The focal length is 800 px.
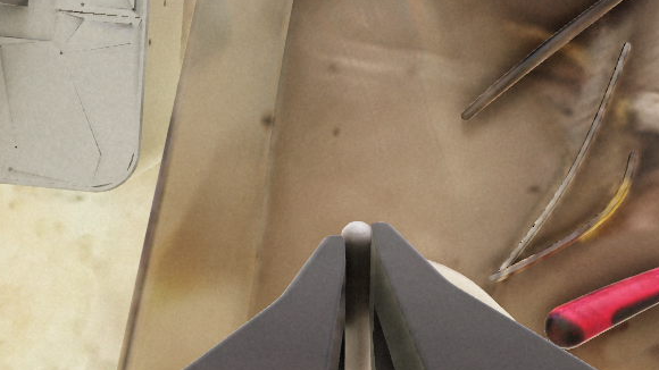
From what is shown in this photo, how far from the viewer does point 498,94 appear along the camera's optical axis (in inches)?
12.68

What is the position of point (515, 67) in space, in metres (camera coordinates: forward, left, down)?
(0.321, -0.075, -0.047)

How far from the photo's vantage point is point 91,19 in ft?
2.729

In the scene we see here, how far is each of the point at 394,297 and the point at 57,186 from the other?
0.824 metres

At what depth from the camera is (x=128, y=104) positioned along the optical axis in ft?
2.776

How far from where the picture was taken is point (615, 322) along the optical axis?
326 millimetres

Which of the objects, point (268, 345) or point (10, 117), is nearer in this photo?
point (268, 345)

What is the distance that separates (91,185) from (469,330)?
2.705 feet

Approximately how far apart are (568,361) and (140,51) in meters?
0.810

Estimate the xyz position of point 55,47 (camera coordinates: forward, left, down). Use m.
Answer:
(0.837, 0.286, -0.144)

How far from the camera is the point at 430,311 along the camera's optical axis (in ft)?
0.279

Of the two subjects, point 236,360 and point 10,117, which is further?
point 10,117

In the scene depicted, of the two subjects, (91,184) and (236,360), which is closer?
(236,360)

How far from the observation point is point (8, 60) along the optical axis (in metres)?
0.840

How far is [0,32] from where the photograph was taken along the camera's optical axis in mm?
837

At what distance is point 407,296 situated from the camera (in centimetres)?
9.0

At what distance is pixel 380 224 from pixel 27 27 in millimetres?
798
